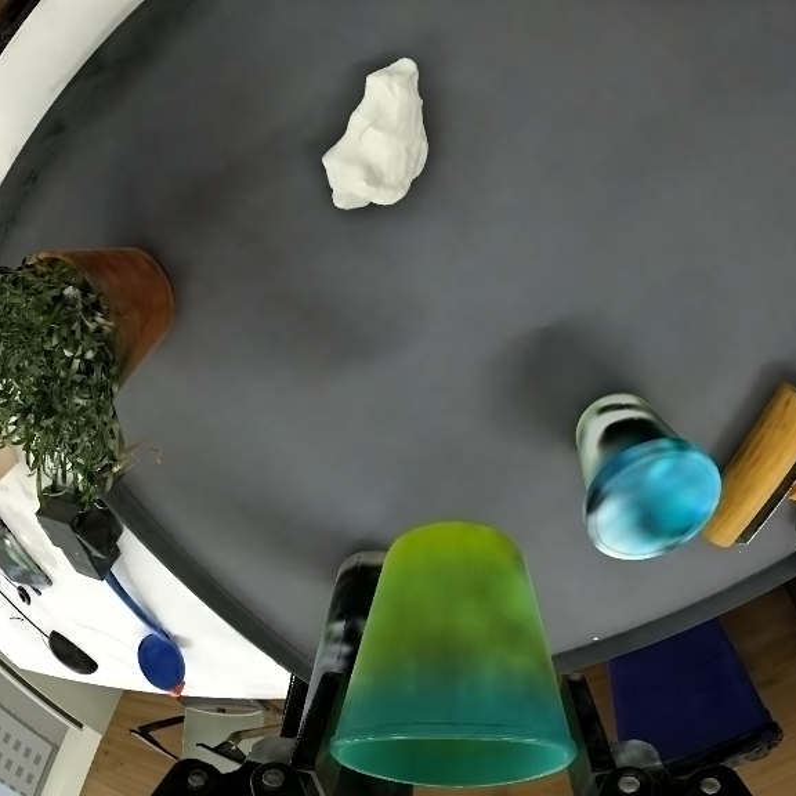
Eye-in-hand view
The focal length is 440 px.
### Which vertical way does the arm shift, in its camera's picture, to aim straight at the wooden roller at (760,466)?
up

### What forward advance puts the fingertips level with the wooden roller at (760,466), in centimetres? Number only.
12.7

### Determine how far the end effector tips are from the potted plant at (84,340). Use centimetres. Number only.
19.4

